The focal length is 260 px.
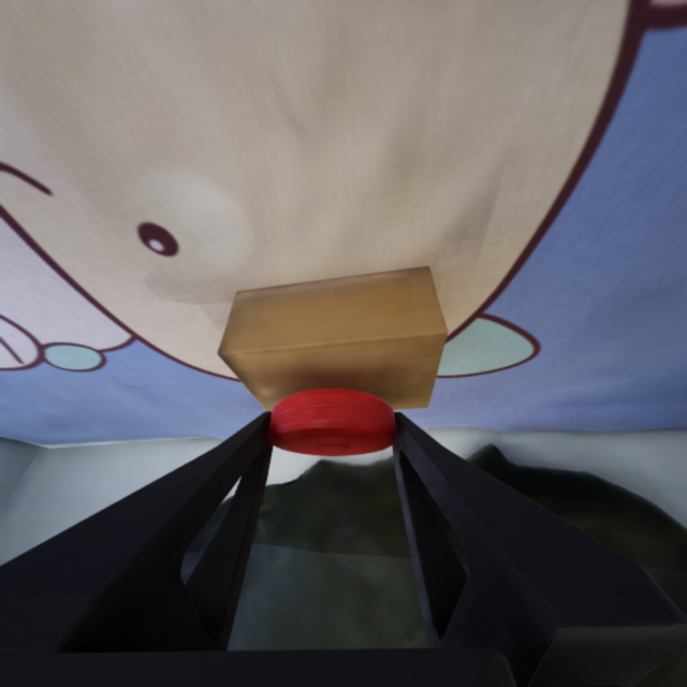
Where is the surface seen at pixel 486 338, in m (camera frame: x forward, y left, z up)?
(0.147, -0.082, 0.003)

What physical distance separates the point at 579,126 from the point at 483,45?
3.6cm

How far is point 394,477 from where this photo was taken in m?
0.20

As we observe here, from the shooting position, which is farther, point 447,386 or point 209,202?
point 447,386

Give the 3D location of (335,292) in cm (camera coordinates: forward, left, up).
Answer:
(10.7, 0.3, 2.1)

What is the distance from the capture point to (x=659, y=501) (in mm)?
182

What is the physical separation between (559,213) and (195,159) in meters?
0.12

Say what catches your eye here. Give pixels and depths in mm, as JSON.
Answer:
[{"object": "brown block", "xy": [282, 323], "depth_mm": 102}, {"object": "red tape measure", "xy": [361, 414], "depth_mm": 88}]

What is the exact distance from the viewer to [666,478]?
7.45 inches

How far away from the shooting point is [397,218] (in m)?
0.09

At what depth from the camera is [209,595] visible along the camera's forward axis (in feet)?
0.23

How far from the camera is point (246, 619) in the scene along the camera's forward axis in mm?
176

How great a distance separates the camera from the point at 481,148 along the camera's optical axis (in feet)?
0.25

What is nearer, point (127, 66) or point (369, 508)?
point (127, 66)

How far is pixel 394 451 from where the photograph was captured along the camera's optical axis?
106 millimetres

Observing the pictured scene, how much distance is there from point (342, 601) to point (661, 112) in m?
0.26

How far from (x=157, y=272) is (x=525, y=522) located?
143 mm

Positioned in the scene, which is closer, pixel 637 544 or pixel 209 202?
pixel 209 202
